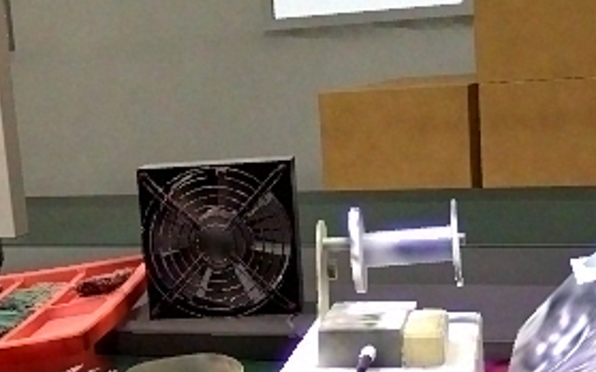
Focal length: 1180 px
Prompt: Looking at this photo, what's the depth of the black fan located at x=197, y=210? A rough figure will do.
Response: Approx. 0.97 m.

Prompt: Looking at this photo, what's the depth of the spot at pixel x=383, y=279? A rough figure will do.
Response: Approx. 1.23 m.

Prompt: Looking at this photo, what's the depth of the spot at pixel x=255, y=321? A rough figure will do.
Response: Approx. 0.96 m.

